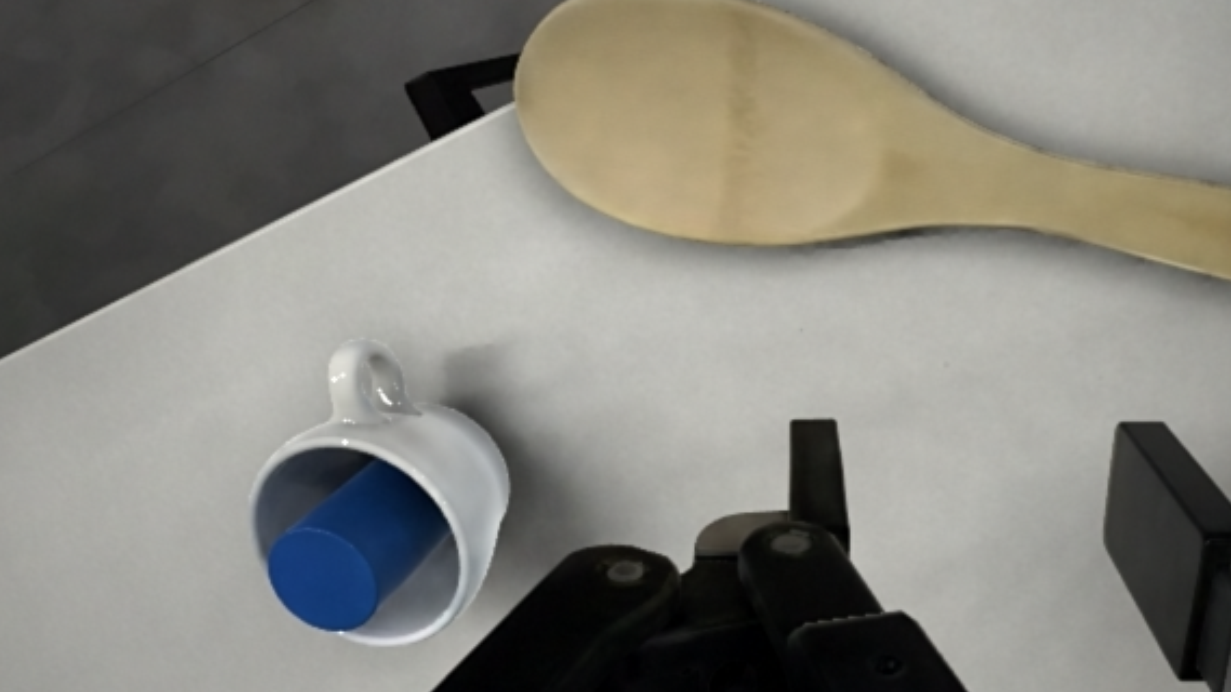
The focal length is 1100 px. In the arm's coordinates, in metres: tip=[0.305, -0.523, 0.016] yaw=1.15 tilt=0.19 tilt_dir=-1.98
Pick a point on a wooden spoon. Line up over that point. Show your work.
Wooden spoon: at (775, 85)
Spot straight below the gripper: (982, 277)
Offset right in the image ~ -0.051 m
Offset up in the image ~ 0.046 m
Image right, in the arm's axes = (cos(yaw), sin(yaw)) = (cos(1.15), sin(1.15)) = (0.408, 0.913)
Image up, in the arm's axes = (-sin(yaw), cos(yaw)) = (-0.913, 0.408)
Move = offset right * image right + offset up * image up = -0.051 * (0.408, 0.913) + 0.046 * (-0.913, 0.408) = (-0.063, -0.028) m
Goal = tip + move = (0.305, -0.523) + (-0.063, -0.028) = (0.242, -0.551) m
Distance to move = sqrt((-0.063)**2 + (-0.028)**2) = 0.069 m
Lined up already (within 0.02 m)? 0.069 >= 0.02, so no
